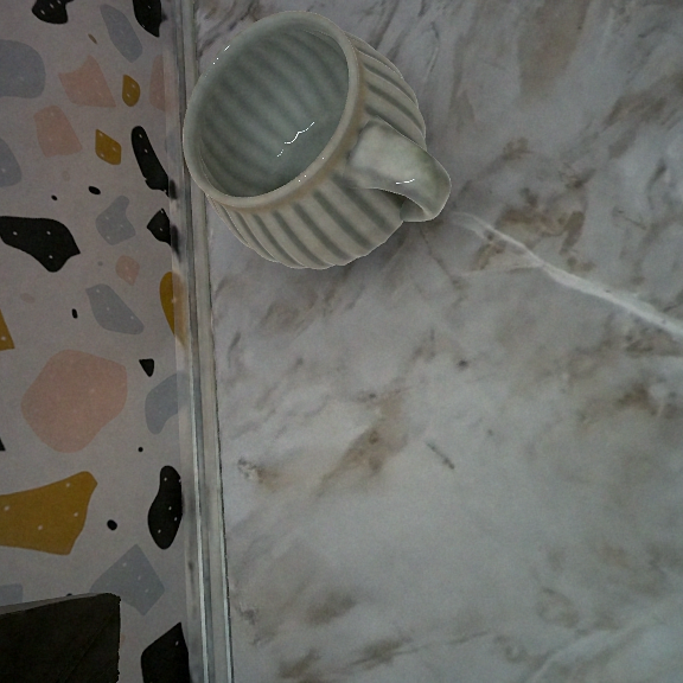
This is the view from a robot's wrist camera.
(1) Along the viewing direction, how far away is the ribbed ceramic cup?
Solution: ~9.9 inches
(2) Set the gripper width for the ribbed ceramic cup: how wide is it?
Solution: ~3.8 inches
